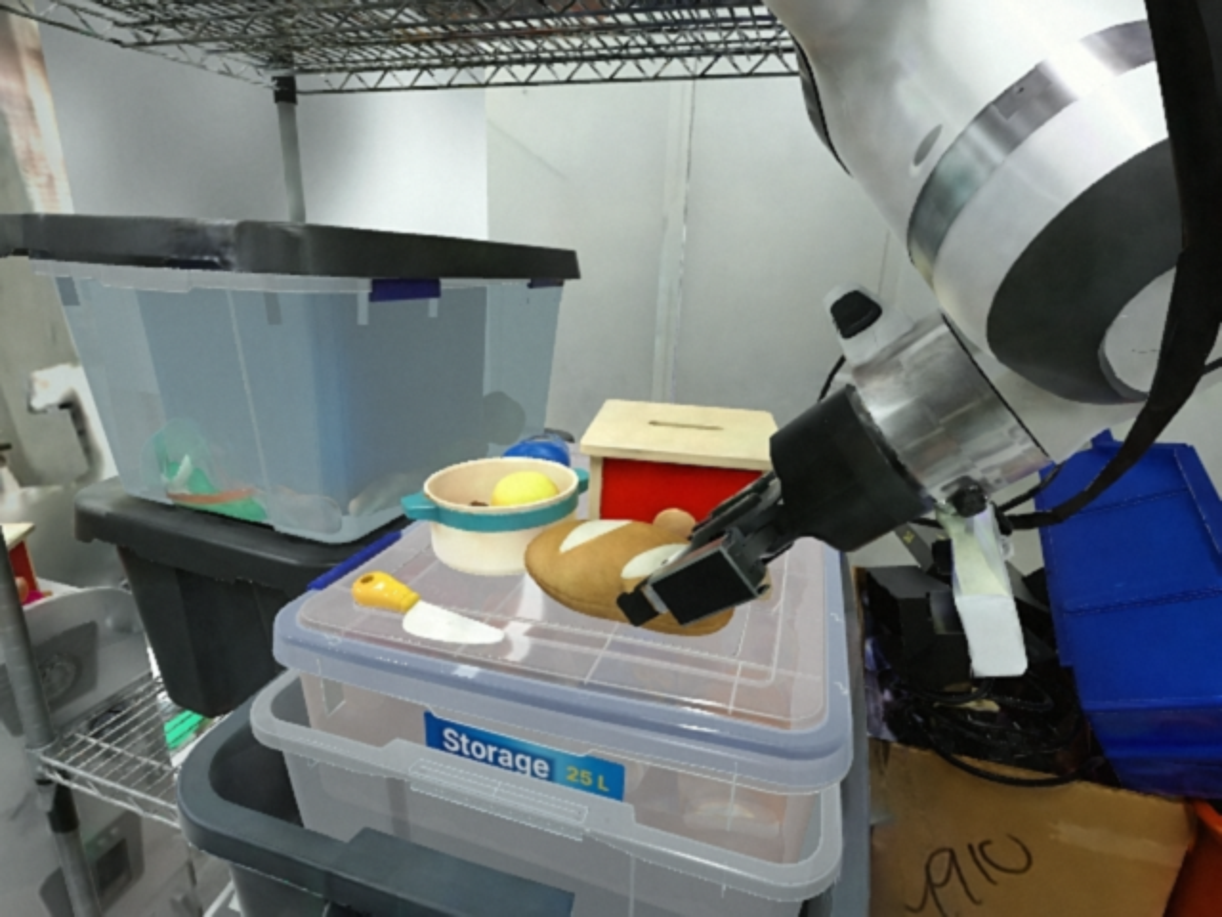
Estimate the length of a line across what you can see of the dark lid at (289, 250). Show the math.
Real span ≈ 4.1 cm
Edge pixels: (288, 274), (291, 221)
Apparent span = √((291 − 288)² + (274 − 221)²) = 53 px
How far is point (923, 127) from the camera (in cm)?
21.6
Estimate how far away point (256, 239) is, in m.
0.517
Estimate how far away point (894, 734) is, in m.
0.586
